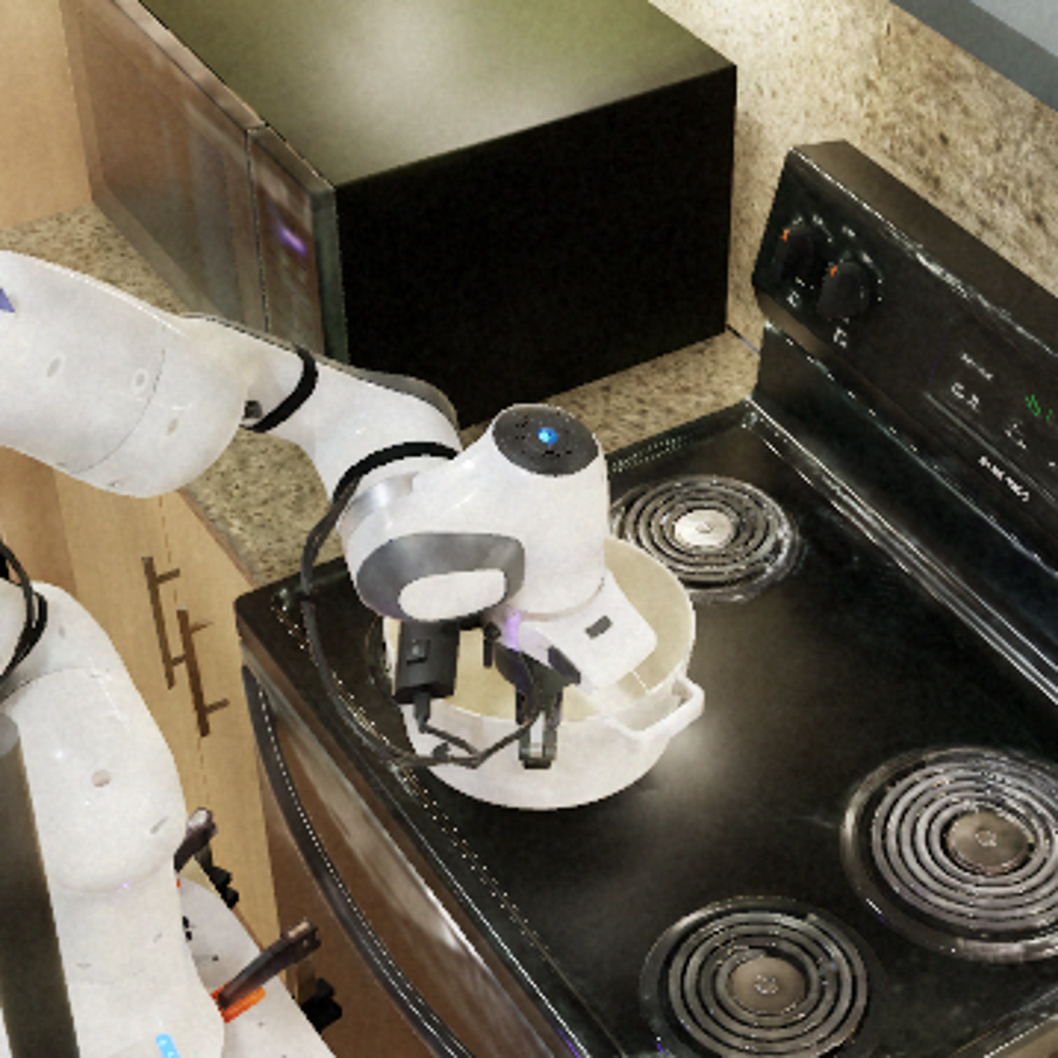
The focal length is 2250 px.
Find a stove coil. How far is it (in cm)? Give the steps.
Location: (779, 988)
Endpoints: (669, 985), (865, 985)
Apparent span = 865 - 669 = 196 px
Actual span ~ 14.8 cm
Depth = focal length * actual span / apparent span = 2250 * 14.8 / 196 = 169.9 cm
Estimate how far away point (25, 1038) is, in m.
1.164
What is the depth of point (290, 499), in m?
2.201
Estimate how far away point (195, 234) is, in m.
2.297
